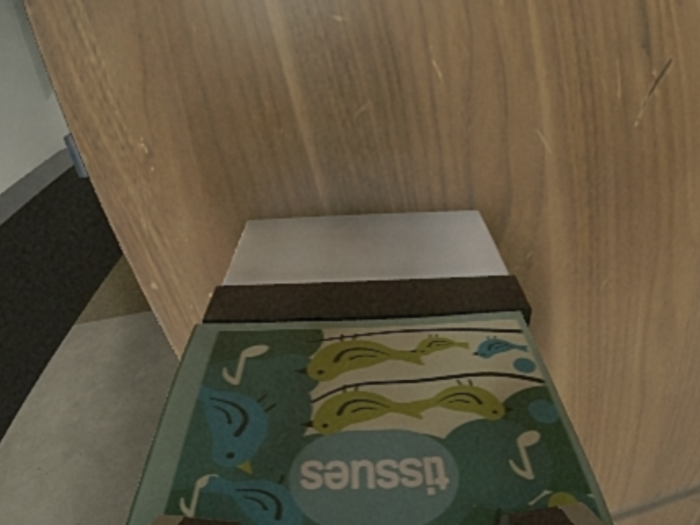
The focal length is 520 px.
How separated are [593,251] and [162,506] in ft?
0.76

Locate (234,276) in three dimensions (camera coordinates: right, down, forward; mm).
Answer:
(-45, 5, 197)

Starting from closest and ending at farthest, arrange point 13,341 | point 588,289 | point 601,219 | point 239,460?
point 239,460, point 601,219, point 588,289, point 13,341

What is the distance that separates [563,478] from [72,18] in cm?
25.0

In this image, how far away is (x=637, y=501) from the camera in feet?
1.24

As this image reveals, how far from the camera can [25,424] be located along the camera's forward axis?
1.04 meters

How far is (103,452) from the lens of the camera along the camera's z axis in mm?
923

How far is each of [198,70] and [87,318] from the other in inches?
54.89

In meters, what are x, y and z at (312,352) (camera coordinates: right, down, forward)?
(-0.011, 0.027, 0.153)

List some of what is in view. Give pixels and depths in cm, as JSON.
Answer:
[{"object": "black lid", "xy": [330, 305], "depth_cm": 17.5}]

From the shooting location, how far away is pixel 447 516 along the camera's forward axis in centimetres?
10.1

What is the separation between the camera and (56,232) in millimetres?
510

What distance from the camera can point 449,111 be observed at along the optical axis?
215 millimetres

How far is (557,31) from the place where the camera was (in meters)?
0.20

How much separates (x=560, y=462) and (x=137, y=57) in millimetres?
218

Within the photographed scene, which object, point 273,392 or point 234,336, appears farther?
point 234,336

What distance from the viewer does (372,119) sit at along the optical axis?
21.7 cm

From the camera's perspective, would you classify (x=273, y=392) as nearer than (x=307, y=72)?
Yes
